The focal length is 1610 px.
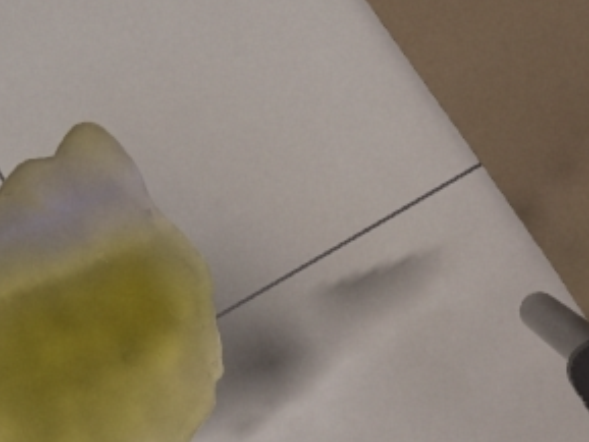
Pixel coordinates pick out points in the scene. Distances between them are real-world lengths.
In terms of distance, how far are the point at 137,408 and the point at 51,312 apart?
1.25 inches

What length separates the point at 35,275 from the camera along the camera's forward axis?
398 millimetres

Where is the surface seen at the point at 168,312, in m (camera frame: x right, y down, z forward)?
(-0.031, 0.023, 0.398)

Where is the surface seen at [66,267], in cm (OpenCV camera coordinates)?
(-5.6, 1.2, 39.8)

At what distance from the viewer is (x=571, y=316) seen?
2.476 feet

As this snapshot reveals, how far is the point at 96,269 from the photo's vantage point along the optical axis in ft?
1.30

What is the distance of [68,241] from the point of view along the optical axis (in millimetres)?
399

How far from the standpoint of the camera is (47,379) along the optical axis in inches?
15.73

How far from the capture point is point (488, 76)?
0.98 meters

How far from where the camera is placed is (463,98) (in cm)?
98.0

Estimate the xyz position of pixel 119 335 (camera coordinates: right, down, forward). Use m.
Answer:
(-0.043, 0.028, 0.399)

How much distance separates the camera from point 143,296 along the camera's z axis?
15.64 inches

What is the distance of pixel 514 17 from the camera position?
97.7 centimetres
